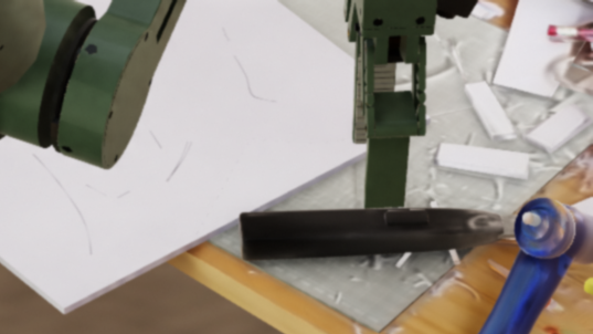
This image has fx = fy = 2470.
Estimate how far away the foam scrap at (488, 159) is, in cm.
156.7
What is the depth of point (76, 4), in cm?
111.8
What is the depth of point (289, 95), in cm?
159.9
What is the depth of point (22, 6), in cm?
99.7
